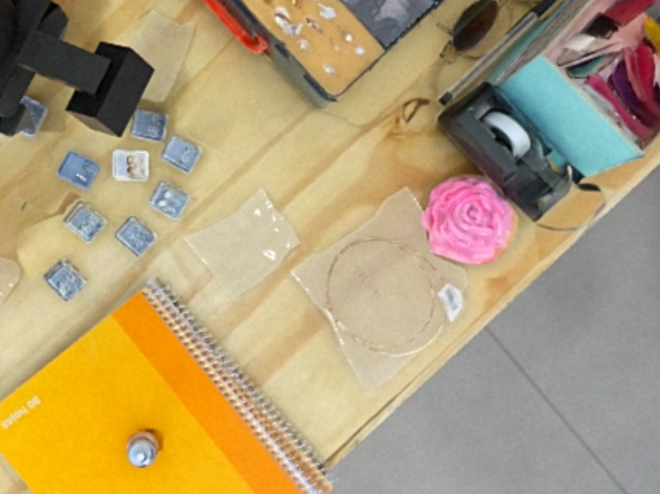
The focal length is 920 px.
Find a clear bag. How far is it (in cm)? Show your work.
Pixel: (391, 250)
Endpoints: (348, 234), (426, 347)
Size in pixels = √((426 - 348)² + (347 - 234)²) = 137 px
Physical size ≈ 10.2 cm
Depth = focal length · physical size / size in pixels = 920 · 10.2 / 137 = 68.5 cm
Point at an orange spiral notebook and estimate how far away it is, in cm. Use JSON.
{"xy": [183, 391], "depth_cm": 63.9}
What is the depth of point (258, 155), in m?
0.680
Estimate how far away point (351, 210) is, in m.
0.687
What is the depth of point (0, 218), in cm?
65.2
